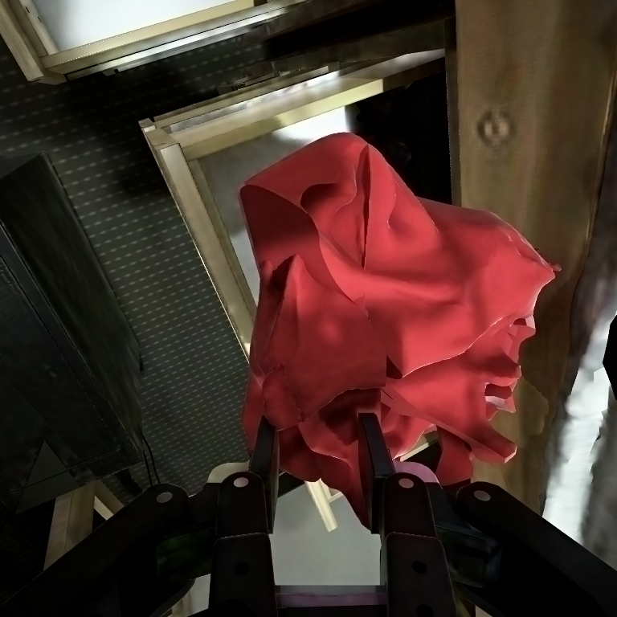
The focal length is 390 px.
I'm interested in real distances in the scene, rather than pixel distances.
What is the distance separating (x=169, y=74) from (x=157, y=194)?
274 mm

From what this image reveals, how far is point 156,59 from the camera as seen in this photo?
82.5 cm

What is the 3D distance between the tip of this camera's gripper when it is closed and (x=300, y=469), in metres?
0.039

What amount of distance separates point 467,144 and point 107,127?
893 millimetres

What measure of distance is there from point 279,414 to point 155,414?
1.289m

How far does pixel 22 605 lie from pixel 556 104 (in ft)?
0.952

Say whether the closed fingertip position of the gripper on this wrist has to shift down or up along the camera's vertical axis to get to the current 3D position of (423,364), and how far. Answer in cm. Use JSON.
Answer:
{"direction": "up", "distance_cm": 2.7}

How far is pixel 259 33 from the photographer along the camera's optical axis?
76.0 centimetres

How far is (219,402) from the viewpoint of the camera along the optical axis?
1365mm

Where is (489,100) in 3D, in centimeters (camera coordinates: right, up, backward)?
(11.8, 13.5, -25.4)

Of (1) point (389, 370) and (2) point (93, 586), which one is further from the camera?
(1) point (389, 370)

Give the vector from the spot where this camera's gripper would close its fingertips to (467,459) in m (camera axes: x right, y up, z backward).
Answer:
(0.064, -0.015, -0.015)

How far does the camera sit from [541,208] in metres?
0.252

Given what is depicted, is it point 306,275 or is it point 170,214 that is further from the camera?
point 170,214

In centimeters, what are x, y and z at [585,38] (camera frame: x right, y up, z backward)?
(13.4, 13.1, -18.9)

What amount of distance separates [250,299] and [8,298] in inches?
15.13

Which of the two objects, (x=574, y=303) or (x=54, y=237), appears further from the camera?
(x=54, y=237)

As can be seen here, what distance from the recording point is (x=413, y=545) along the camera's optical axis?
3.19 inches

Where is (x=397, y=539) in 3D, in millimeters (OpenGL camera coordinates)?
(19, -49, -82)

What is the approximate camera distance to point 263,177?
0.143m

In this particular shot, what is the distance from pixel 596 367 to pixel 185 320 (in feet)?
3.550

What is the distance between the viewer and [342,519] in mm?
1448

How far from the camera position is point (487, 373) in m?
0.173

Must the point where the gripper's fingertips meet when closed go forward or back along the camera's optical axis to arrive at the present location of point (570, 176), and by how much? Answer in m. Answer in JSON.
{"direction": "forward", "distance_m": 0.074}

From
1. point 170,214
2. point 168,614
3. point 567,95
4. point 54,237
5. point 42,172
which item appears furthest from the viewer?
point 168,614

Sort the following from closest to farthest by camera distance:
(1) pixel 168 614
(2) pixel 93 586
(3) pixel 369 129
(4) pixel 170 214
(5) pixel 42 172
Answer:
1. (2) pixel 93 586
2. (3) pixel 369 129
3. (5) pixel 42 172
4. (4) pixel 170 214
5. (1) pixel 168 614

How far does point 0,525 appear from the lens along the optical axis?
125.1cm
